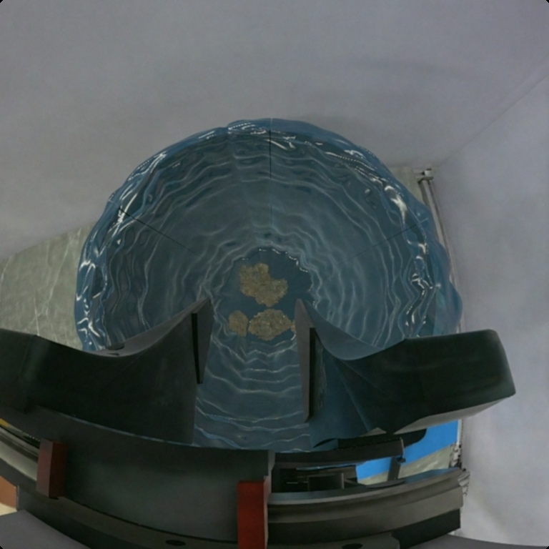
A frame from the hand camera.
1. Is it pixel (x=53, y=92) or pixel (x=332, y=73) that's closer to the camera?
Looking at pixel (x=53, y=92) and pixel (x=332, y=73), what sits nearer the lens is pixel (x=53, y=92).
2. Is it pixel (x=176, y=25) or pixel (x=53, y=179) that's closer to the camera?
Looking at pixel (x=176, y=25) and pixel (x=53, y=179), what sits nearer the lens is pixel (x=176, y=25).
3. Is it pixel (x=219, y=7) or pixel (x=354, y=89) that's closer to the camera?
Looking at pixel (x=219, y=7) and pixel (x=354, y=89), what sits nearer the lens is pixel (x=219, y=7).
4. Has pixel (x=60, y=269) got more than 18 centimetres of space between it and the camera?
yep
